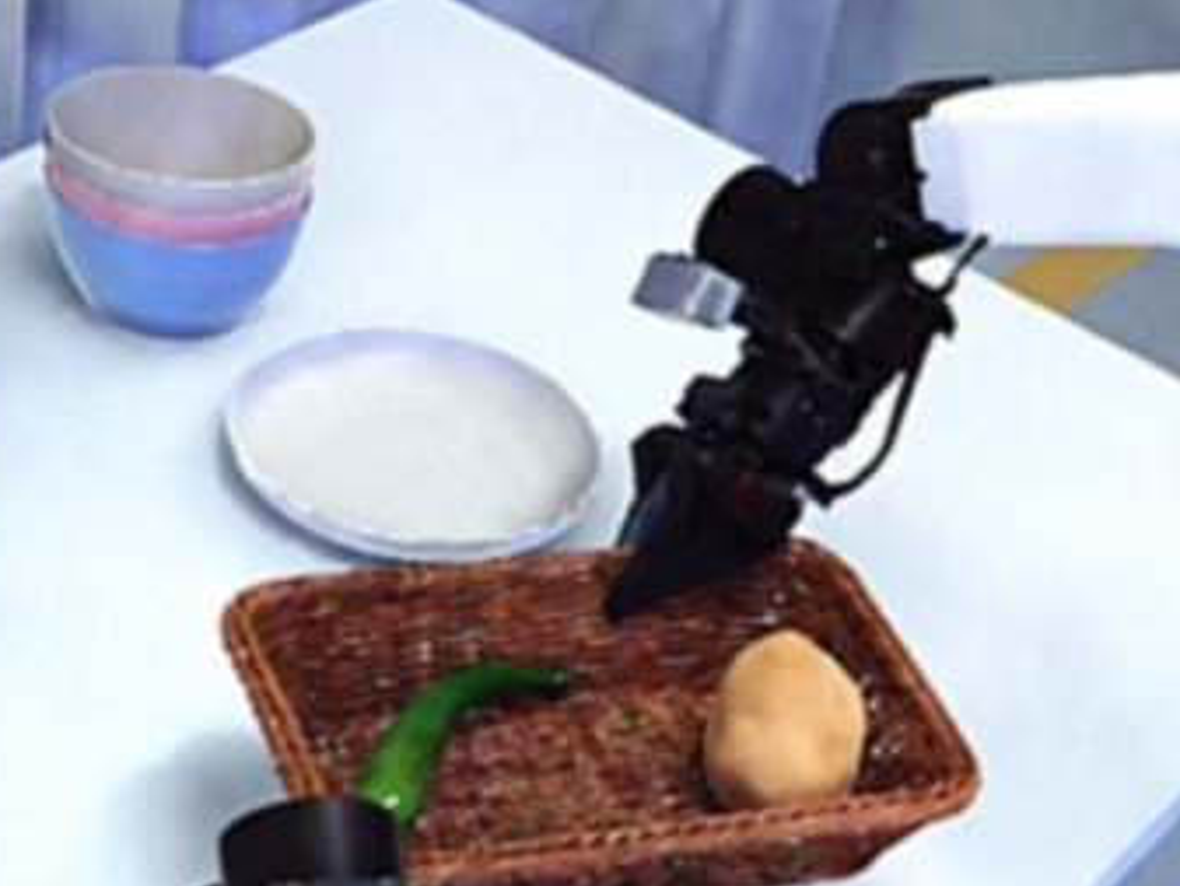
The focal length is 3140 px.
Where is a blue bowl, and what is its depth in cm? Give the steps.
Location: (180, 299)
Endpoints: (59, 248), (286, 266)
Size in the image = sqrt((286 - 59)^2 + (266 - 248)^2) = 228 px
Actual size ≈ 11.8 cm
Depth = focal length * actual size / size in the image = 3140 * 11.8 / 228 = 162.5 cm
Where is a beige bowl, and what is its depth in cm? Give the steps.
Location: (169, 152)
Endpoints: (49, 141), (318, 141)
Size in the image = 318 - 49 = 269 px
Actual size ≈ 14.4 cm
Depth = focal length * actual size / size in the image = 3140 * 14.4 / 269 = 168.1 cm
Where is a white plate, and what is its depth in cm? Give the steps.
Location: (316, 439)
Endpoints: (231, 443), (601, 443)
Size in the image = 601 - 231 = 370 px
Actual size ≈ 19.1 cm
Depth = focal length * actual size / size in the image = 3140 * 19.1 / 370 = 162.1 cm
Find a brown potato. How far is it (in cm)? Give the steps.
Location: (768, 716)
Endpoints: (707, 723), (864, 723)
Size in the image = 864 - 707 = 157 px
Actual size ≈ 6.5 cm
Depth = focal length * actual size / size in the image = 3140 * 6.5 / 157 = 130.0 cm
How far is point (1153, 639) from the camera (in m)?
1.612
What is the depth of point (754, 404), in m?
1.346
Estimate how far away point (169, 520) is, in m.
1.553
